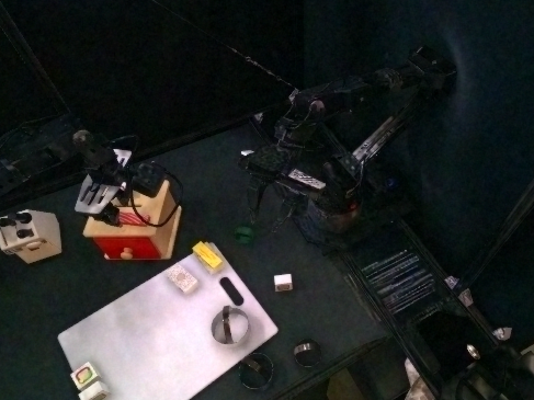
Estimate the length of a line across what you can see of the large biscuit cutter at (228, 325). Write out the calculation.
Real size ≈ 8.4 cm
Opposite edges: (217, 314), (245, 342)
Apparent size = √((245 - 217)² + (342 - 314)²) = 40 px
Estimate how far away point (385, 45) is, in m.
0.819
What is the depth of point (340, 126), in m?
1.147
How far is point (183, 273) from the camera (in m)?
0.847
